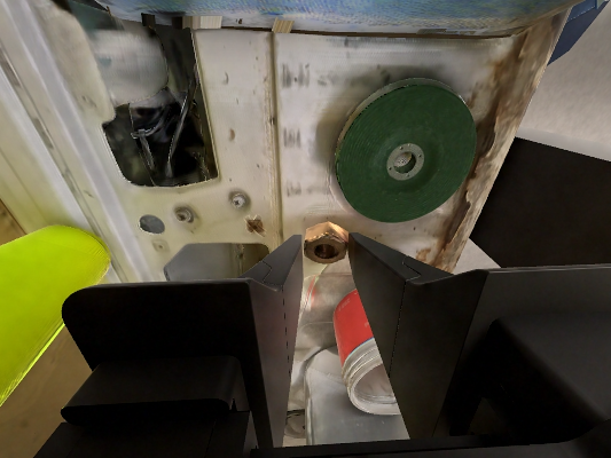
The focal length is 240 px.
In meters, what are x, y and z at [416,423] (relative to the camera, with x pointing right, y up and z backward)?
(0.028, -0.049, -0.059)

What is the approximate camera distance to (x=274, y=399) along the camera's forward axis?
0.05 meters

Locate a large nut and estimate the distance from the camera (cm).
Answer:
(320, 235), 10.2 cm

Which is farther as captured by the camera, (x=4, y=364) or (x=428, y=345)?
(x=4, y=364)

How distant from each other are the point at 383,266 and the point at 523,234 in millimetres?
293

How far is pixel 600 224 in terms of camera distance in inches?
7.68

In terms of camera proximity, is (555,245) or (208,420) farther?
(555,245)

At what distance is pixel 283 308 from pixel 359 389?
0.23 metres

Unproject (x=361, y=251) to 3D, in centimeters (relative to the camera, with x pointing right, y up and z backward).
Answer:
(2.1, -0.9, -8.8)

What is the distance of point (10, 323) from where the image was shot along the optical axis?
133 mm

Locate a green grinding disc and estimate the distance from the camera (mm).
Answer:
(373, 156), 166 mm

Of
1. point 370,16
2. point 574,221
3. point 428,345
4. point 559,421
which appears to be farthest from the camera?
point 574,221

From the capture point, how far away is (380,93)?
0.492 feet

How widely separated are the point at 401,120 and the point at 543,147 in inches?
8.24

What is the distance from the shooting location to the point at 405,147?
166mm

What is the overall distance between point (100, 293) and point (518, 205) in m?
0.36

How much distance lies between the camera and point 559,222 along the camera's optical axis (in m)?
0.23

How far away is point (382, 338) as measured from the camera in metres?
0.08

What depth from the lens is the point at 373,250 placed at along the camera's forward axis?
0.269 ft
